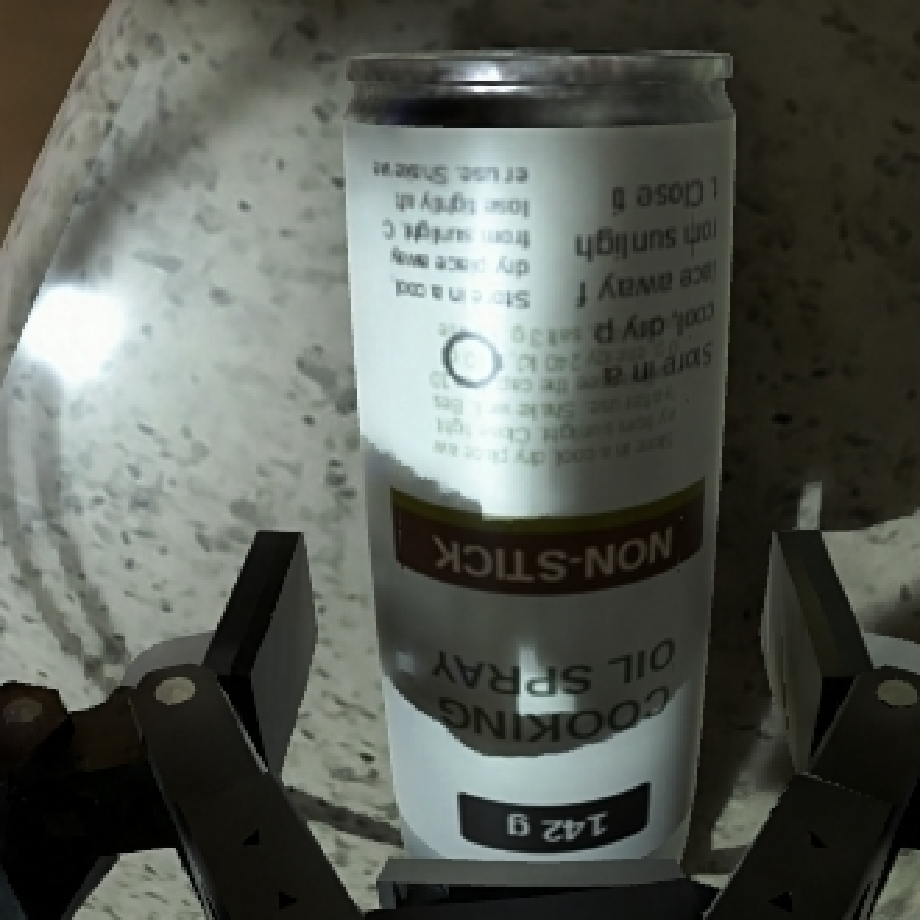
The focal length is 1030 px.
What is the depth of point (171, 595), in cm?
18.9
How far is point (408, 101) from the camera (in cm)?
11.6
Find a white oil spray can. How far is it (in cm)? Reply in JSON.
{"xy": [489, 196], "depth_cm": 11.4}
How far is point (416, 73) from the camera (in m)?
0.113
